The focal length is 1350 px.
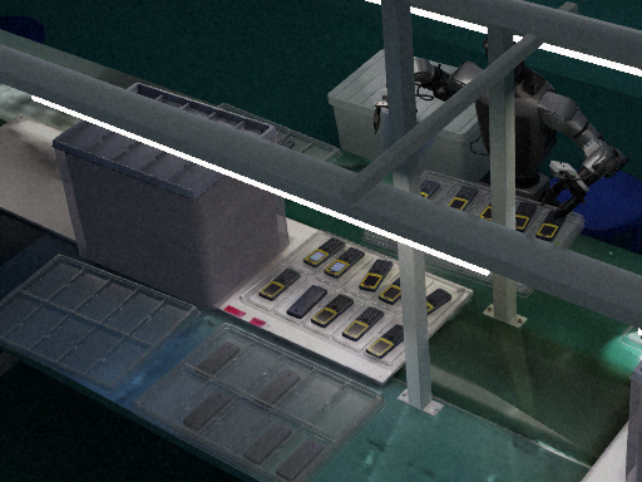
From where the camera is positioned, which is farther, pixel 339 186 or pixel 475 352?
pixel 475 352

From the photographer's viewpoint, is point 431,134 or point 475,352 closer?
point 431,134

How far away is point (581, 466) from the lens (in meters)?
2.928

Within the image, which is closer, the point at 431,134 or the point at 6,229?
the point at 431,134

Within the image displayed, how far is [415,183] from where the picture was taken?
2743mm

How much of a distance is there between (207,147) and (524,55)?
0.709 m

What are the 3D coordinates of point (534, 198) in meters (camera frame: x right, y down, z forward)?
(0.598, -0.117, 3.778)

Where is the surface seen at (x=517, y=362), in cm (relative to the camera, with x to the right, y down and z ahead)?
(46.6, 28.7, 320.7)

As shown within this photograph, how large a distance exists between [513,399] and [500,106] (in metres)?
0.680

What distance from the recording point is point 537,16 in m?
2.293

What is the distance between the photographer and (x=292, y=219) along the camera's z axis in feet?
12.290

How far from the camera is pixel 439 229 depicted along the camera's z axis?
7.991 feet

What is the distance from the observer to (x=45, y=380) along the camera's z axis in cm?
443.1

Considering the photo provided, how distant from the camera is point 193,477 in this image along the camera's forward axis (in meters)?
4.028

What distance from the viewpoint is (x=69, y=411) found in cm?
430.6

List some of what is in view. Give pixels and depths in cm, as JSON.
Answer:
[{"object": "metal upright post", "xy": [503, 202], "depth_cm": 310.3}, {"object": "white work board", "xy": [347, 363], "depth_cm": 323.7}, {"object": "phone tray", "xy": [252, 295], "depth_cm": 346.9}, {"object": "clear tray", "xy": [49, 308], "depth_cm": 352.2}]

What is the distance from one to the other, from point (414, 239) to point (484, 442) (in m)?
0.737

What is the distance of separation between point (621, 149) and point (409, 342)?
2456 mm
